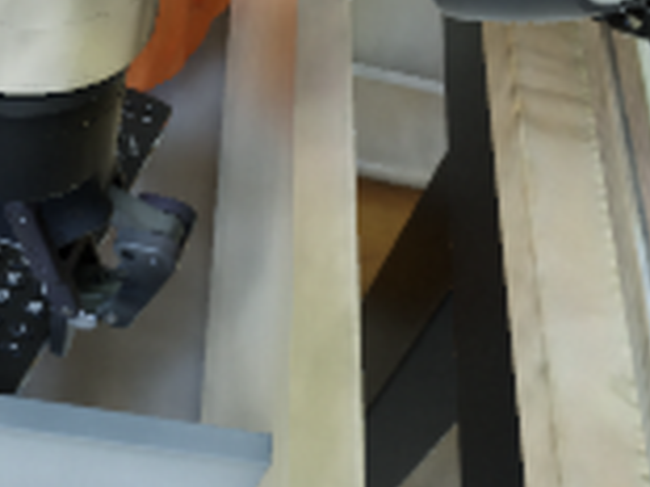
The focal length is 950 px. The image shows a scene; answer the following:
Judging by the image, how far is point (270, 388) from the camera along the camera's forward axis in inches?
13.36

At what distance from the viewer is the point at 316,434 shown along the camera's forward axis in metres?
0.299

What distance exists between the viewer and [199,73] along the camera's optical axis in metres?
0.646

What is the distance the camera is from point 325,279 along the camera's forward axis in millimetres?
337

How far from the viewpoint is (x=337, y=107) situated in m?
0.390

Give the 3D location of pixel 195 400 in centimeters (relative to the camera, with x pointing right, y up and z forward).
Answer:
(-7.1, -8.5, 49.6)

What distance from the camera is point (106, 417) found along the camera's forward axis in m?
0.306

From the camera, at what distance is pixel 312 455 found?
0.295 m

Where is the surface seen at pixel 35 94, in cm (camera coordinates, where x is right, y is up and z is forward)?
(-8.1, 4.1, 26.2)

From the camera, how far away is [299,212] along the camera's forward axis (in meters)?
0.357

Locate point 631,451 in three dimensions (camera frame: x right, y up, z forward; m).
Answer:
(0.100, -0.069, 0.314)

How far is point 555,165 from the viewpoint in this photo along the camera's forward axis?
389mm
